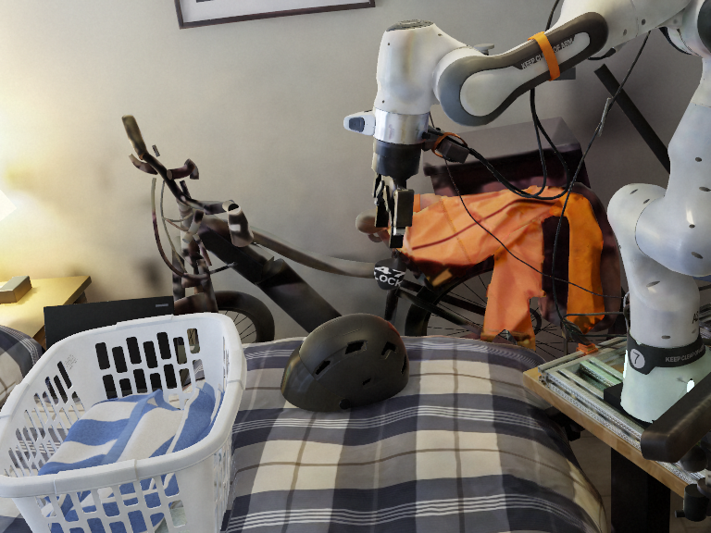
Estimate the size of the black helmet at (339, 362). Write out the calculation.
True span: about 28.1 cm
Endpoints: (283, 375), (406, 349)
Span in pixels = sqrt((406 - 283)^2 + (375 - 349)^2) = 126 px
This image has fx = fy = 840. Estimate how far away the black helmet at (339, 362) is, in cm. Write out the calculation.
Distance = focal length * true span / span in pixels = 840 * 28.1 / 126 = 187.3 cm
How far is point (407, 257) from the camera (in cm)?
246.7
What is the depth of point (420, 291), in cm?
261.8
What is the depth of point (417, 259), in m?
2.396
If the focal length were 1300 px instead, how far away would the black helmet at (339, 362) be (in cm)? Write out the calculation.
Distance = focal length * true span / span in pixels = 1300 * 28.1 / 126 = 289.9 cm
